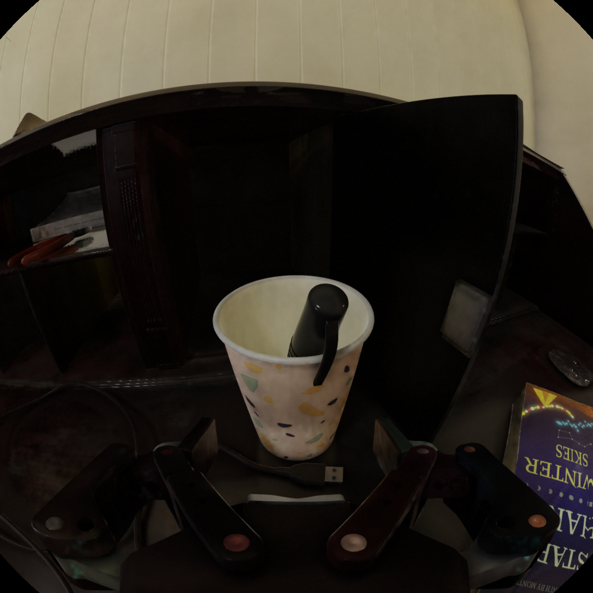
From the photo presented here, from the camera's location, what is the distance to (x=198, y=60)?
0.32 metres

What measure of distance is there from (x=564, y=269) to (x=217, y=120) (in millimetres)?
540

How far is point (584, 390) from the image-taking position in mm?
176

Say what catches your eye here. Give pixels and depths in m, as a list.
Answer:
- black usb cable (303, 476): 0.150 m
- dark upright panel (433, 160): 0.118 m

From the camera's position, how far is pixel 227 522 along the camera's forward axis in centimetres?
4.8

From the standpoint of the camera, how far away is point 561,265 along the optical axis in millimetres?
297

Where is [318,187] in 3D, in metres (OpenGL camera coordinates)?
(0.026, 0.127, -0.297)

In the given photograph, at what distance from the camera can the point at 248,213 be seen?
437 millimetres

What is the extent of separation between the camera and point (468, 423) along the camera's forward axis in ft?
0.60

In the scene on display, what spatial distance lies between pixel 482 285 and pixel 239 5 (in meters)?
0.59

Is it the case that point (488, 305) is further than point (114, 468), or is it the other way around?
point (488, 305)

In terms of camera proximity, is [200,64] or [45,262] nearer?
[45,262]

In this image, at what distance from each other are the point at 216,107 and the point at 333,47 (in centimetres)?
41.8

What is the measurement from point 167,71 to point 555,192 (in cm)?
69.8

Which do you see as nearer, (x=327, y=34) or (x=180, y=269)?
(x=180, y=269)

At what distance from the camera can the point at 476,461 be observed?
0.07m

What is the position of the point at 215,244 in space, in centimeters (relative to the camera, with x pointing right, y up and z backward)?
(-14.0, 9.0, -44.6)

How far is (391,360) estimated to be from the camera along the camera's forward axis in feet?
0.61
